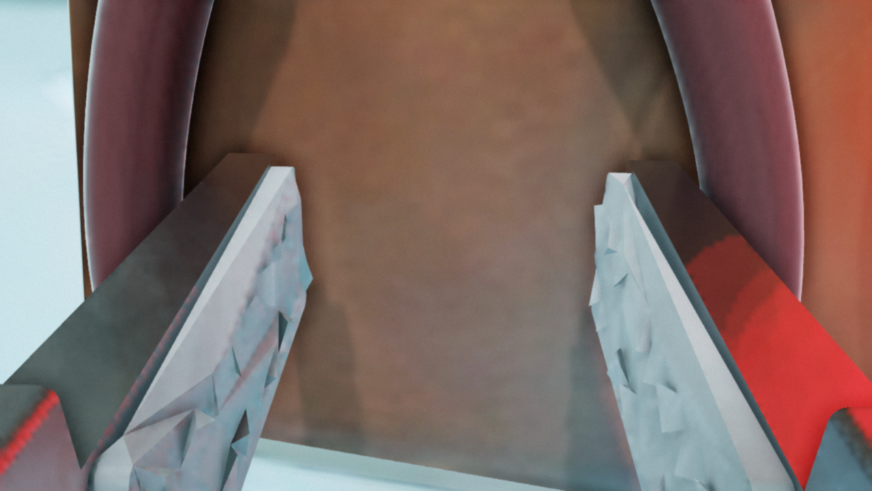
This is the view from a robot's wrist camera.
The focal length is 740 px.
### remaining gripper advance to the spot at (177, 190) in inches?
roughly 0.2 inches

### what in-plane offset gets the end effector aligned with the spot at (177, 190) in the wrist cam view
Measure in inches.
left: 1.1 inches, up: 0.1 inches

